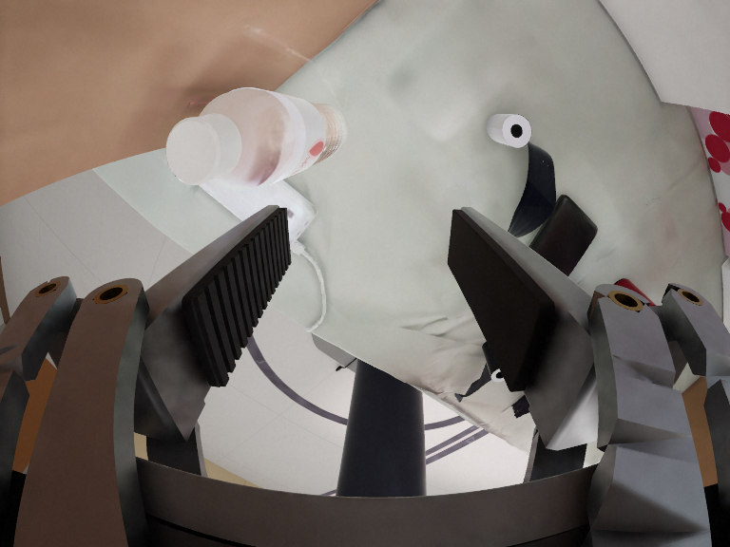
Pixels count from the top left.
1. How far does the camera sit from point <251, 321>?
Maybe 0.071 m.
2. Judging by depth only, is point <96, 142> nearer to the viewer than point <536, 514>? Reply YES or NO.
NO
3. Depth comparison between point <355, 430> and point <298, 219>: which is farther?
The more distant is point <355, 430>.
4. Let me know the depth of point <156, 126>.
Around 0.169 m.
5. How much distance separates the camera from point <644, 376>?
I'd estimate 0.022 m.
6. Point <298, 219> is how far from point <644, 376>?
Roughly 0.351 m.
